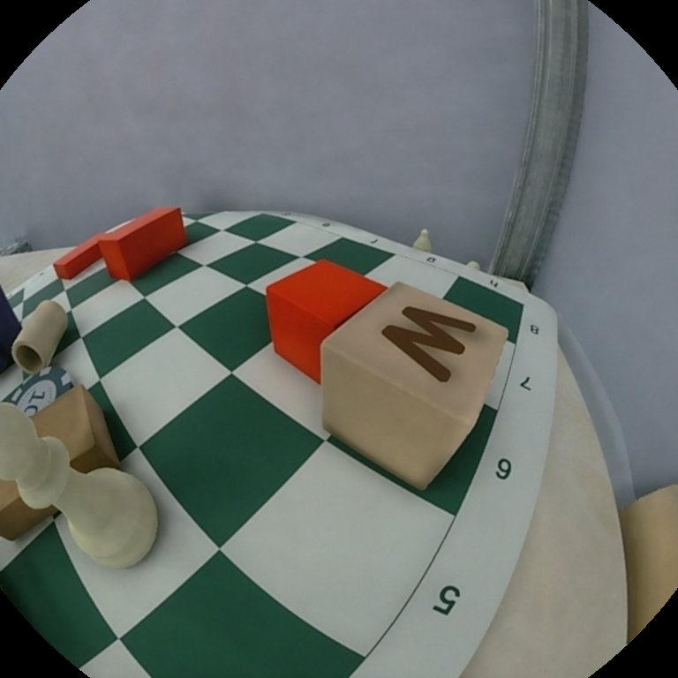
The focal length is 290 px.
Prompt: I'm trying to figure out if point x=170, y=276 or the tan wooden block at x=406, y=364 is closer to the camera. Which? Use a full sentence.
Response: Of the two, point x=170, y=276 and the tan wooden block at x=406, y=364, the one nearest the camera is the tan wooden block at x=406, y=364.

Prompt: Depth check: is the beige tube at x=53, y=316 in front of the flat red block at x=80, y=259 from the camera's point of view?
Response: yep

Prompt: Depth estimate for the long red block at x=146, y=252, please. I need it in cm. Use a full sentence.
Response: From the viewpoint of this photo, the long red block at x=146, y=252 is 13.4 cm away.

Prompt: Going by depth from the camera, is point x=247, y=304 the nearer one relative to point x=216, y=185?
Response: yep

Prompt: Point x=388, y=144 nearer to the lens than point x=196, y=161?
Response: yep

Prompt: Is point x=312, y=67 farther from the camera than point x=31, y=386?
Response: yep

